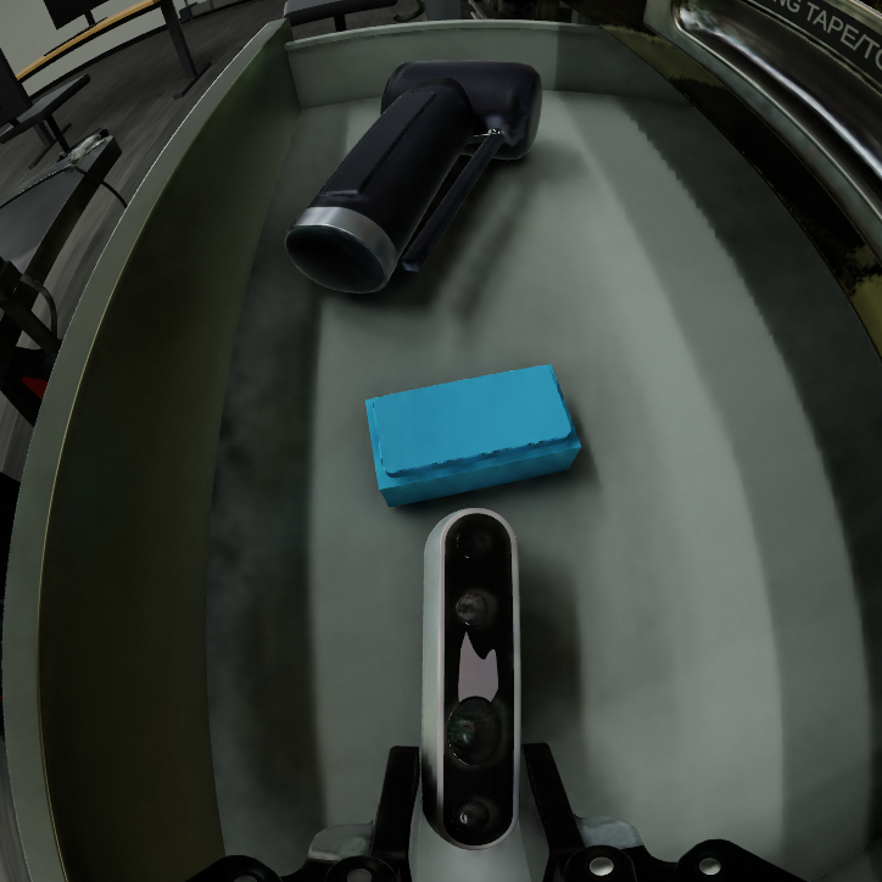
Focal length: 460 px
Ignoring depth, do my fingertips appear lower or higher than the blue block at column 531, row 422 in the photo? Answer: Lower.
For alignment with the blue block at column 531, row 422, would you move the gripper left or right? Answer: Right.
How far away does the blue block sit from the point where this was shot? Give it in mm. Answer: 139 mm.
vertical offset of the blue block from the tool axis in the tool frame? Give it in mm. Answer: Up by 88 mm.
